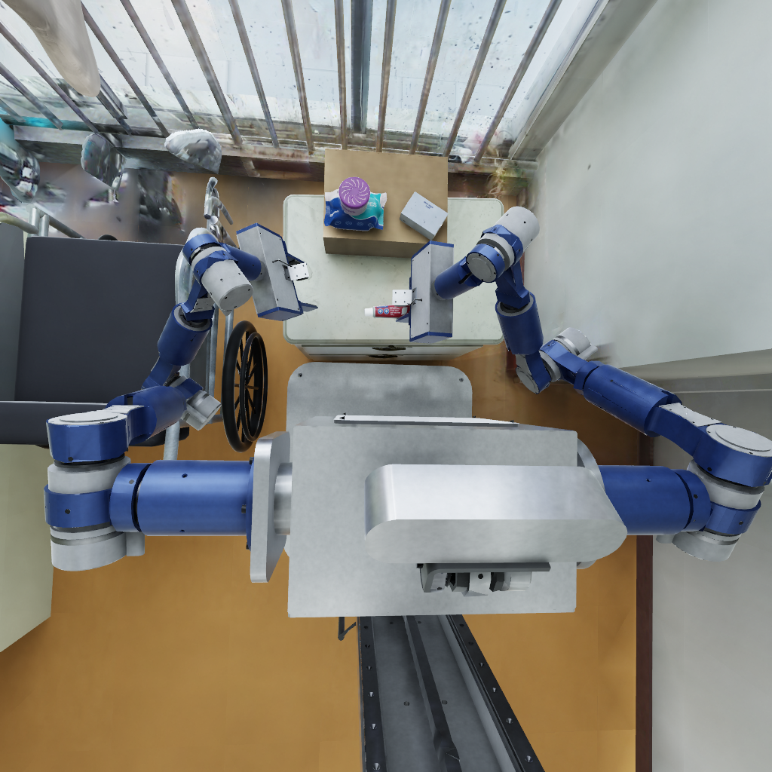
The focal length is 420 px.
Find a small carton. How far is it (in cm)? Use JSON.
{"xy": [421, 221], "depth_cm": 91.4}
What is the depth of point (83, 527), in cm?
43.6
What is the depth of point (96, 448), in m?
0.433
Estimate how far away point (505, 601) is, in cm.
41.1
